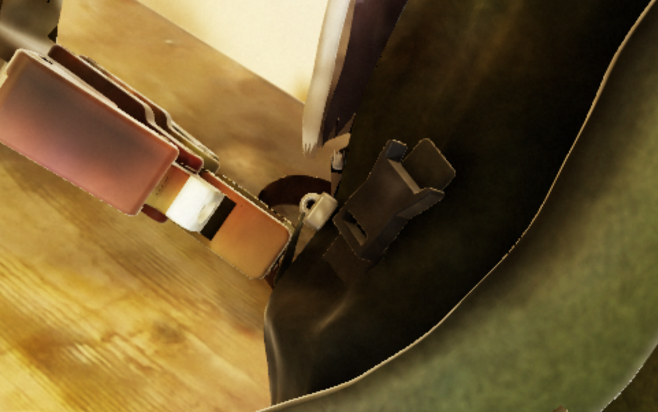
How much distance lies between point (136, 159) and point (638, 225), point to point? Report lengths in cm. Answer in JSON. -> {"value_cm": 14.6}
How much distance separates the camera from point (567, 192)? Report lengths in cm. Answer in JSON. -> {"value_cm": 21.9}
As seen in the photo, which lies farther from the camera: point (638, 225) or point (136, 159)? Answer in JSON. -> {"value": "point (136, 159)"}
